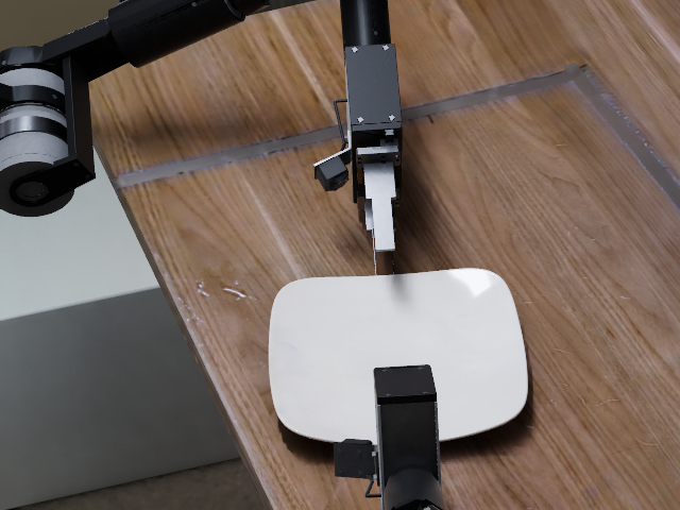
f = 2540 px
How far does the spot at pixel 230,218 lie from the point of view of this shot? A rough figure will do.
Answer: Around 2.3 meters.
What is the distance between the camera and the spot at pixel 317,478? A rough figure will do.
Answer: The depth is 2.0 meters.
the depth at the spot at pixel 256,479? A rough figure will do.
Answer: I'd estimate 2.0 meters.
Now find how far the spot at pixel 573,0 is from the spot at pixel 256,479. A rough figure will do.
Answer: Estimated: 0.7 meters.
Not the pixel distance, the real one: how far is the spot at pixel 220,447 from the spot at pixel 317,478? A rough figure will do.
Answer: Best guess: 1.3 meters.
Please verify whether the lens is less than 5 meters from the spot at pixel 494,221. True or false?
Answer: true
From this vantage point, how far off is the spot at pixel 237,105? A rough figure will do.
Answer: I'd say 2.4 meters.
